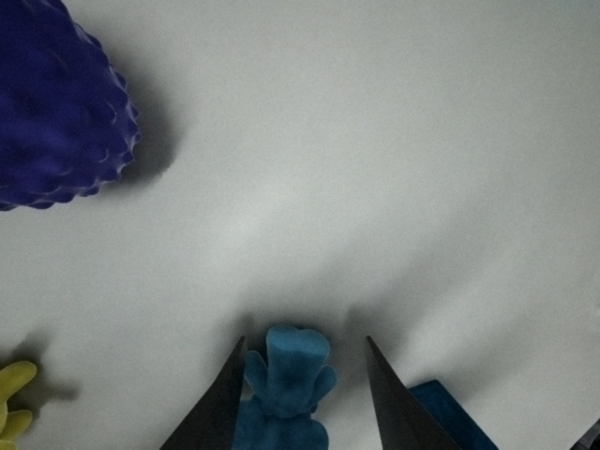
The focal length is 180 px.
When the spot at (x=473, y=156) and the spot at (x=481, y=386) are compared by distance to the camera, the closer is the spot at (x=473, y=156).
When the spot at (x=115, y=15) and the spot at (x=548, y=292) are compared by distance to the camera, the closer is the spot at (x=115, y=15).
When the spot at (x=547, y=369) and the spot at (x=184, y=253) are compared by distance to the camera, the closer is the spot at (x=184, y=253).
